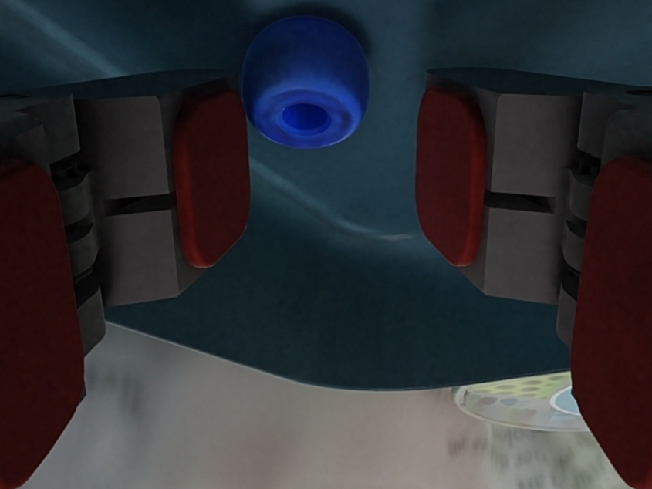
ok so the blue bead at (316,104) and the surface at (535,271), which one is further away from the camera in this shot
The blue bead at (316,104)
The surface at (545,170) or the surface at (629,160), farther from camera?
The surface at (545,170)
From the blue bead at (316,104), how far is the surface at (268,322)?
Approx. 3.5 inches
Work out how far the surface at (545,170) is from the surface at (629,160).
Approx. 1.5 inches
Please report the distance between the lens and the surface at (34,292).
Approx. 2.6 inches
